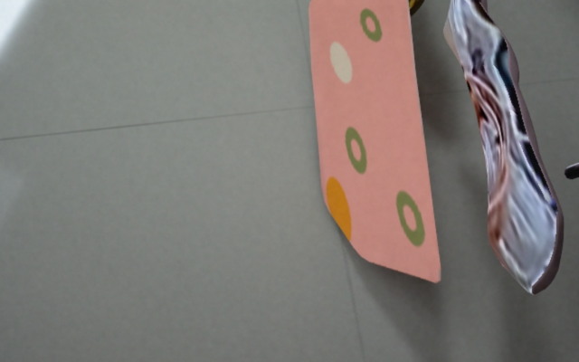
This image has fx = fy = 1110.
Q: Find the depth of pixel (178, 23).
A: 5.4 feet
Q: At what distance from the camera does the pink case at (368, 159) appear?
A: 4.9 feet
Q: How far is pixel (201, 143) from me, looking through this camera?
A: 5.2 feet
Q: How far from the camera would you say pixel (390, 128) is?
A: 4.8 feet
